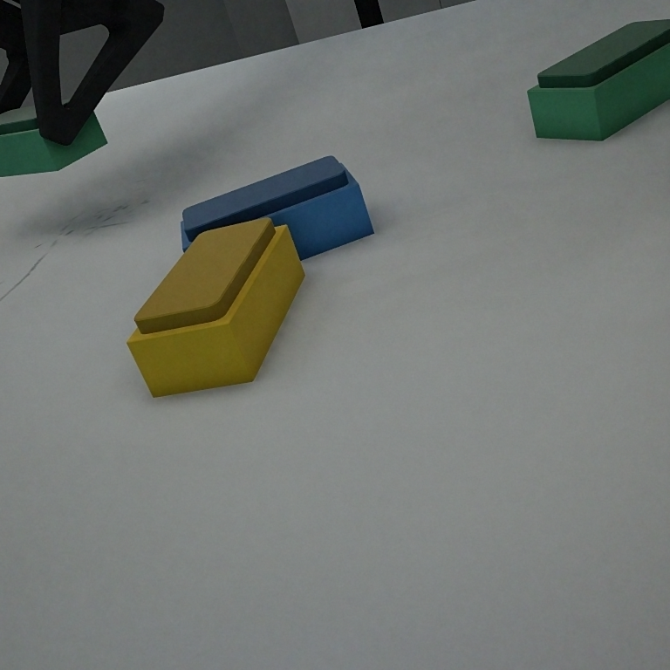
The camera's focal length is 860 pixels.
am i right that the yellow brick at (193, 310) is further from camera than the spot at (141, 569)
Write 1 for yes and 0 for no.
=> 1
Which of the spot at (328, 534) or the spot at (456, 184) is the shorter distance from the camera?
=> spot at (328, 534)
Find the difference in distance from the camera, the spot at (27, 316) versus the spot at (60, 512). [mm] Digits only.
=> 131
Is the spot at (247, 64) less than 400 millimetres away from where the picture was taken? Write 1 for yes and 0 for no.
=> 0
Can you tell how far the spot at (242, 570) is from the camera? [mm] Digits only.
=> 169
